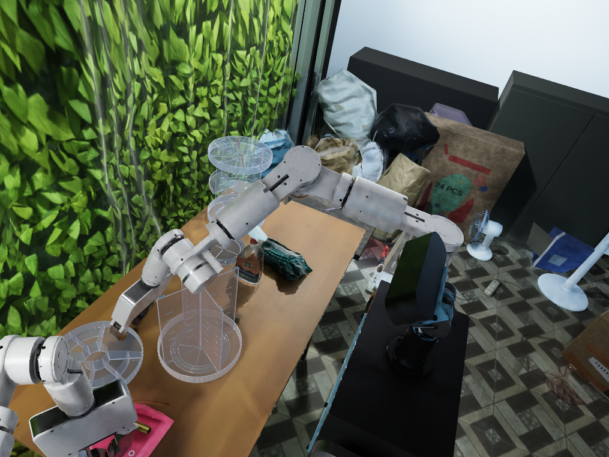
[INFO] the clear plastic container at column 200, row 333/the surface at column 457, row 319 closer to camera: the surface at column 457, row 319
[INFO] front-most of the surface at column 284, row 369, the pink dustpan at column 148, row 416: the pink dustpan at column 148, row 416
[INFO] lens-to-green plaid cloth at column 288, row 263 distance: 1.365 metres
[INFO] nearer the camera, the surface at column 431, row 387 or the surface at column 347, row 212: the surface at column 431, row 387
